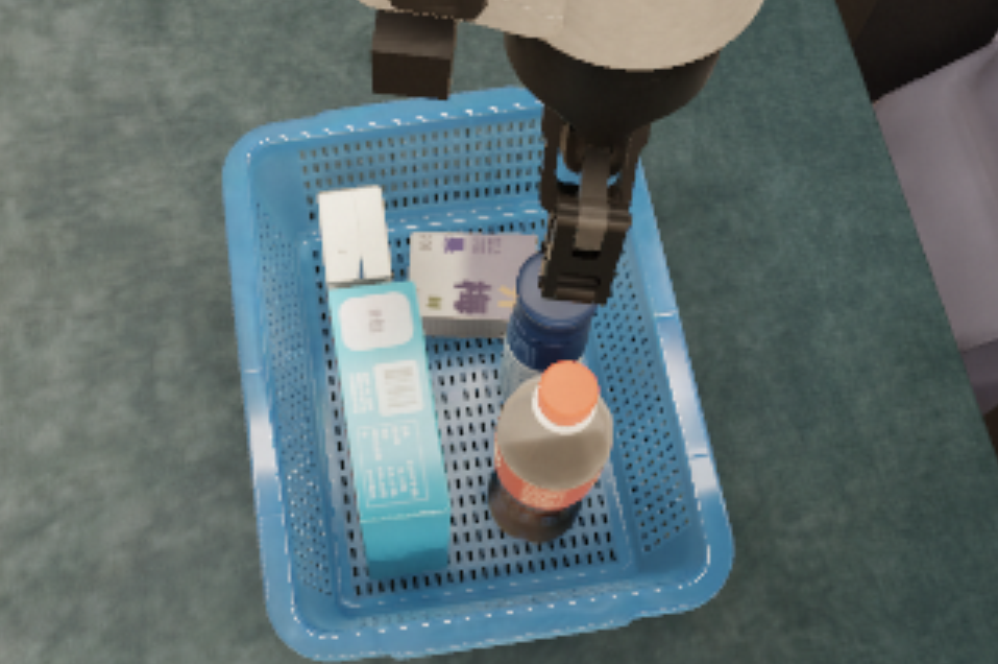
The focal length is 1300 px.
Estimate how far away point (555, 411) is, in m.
0.636
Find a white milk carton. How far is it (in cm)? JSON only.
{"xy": [342, 252], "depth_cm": 81.8}
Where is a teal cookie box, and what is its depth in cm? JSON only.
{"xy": [398, 496], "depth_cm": 69.6}
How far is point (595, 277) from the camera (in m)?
0.486
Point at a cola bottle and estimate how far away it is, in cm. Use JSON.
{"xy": [561, 468], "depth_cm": 67.8}
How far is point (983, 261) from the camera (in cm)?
109.8
